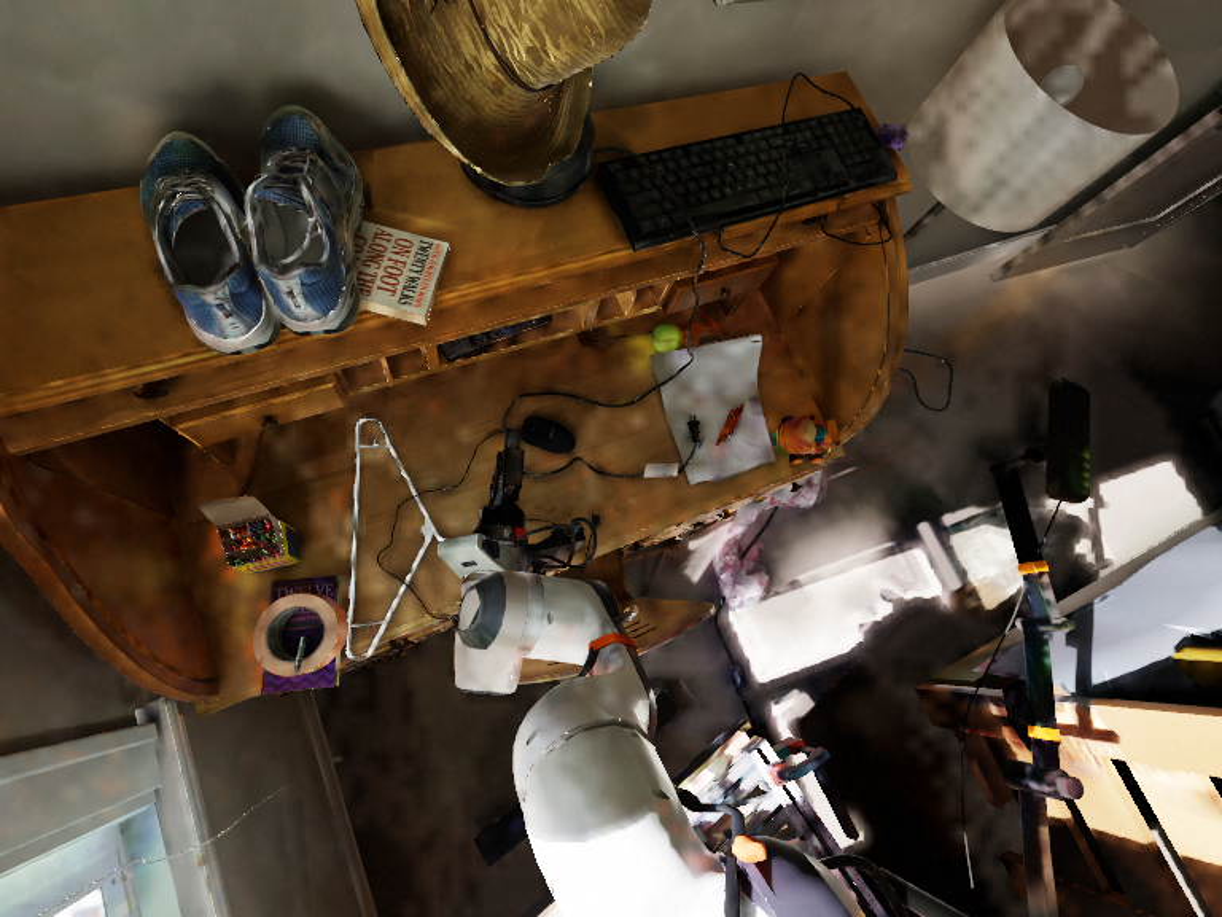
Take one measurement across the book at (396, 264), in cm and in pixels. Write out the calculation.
True span ≈ 10.6 cm
Edges: (383, 315), (405, 232)
Span in the image = √((405 − 383)² + (315 − 232)²) = 86 px
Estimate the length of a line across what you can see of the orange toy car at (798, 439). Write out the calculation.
True span ≈ 12.9 cm
Edges: (773, 441), (839, 436)
Span in the image = √((839 − 773)² + (441 − 436)²) = 66 px
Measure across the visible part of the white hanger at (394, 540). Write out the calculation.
True span ≈ 12.7 cm
Edges: (351, 538), (429, 542)
Span in the image = √((429 − 351)² + (542 − 538)²) = 78 px
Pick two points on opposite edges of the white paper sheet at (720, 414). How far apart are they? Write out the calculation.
True span ≈ 27.4 cm
Edges: (707, 345), (733, 475)
Span in the image = √((733 − 707)² + (475 − 345)²) = 133 px
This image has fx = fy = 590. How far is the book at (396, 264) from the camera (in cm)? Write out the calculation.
Depth = focal length × true span ÷ span in the image = 590 × 10.6 ÷ 86 = 72.7 cm
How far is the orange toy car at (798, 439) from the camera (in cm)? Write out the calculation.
Depth = focal length × true span ÷ span in the image = 590 × 12.9 ÷ 66 = 115.3 cm
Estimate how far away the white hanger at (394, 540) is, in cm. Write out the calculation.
Depth = focal length × true span ÷ span in the image = 590 × 12.7 ÷ 78 = 96.1 cm
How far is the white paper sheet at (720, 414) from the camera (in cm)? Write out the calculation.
Depth = focal length × true span ÷ span in the image = 590 × 27.4 ÷ 133 = 121.5 cm
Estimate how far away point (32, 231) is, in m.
0.62
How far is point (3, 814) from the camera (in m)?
0.53
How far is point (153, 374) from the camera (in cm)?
61.5
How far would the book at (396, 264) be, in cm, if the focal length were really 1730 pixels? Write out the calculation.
Depth = focal length × true span ÷ span in the image = 1730 × 10.6 ÷ 86 = 213.2 cm
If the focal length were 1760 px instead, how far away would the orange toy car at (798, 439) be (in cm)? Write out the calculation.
Depth = focal length × true span ÷ span in the image = 1760 × 12.9 ÷ 66 = 344.0 cm
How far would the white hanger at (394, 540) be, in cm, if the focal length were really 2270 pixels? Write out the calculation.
Depth = focal length × true span ÷ span in the image = 2270 × 12.7 ÷ 78 = 369.6 cm
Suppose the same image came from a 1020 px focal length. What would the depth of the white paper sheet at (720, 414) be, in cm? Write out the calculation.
Depth = focal length × true span ÷ span in the image = 1020 × 27.4 ÷ 133 = 210.1 cm
